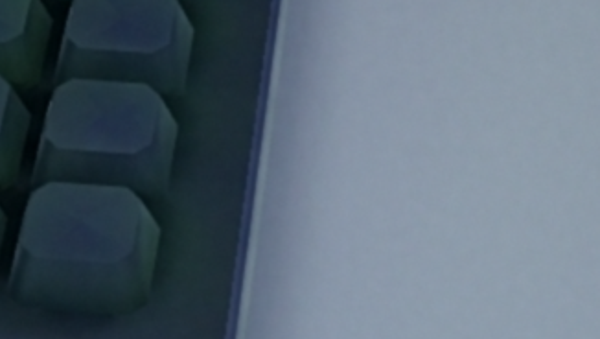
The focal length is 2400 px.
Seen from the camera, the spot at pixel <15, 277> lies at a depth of 285 millimetres.
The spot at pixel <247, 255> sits 294 millimetres from the camera.
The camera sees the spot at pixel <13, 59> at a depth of 308 millimetres.
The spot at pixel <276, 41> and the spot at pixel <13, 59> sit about 36 millimetres from each other.
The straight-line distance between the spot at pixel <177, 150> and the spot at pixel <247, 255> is 19 millimetres.
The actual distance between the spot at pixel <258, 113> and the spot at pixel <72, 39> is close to 26 millimetres.
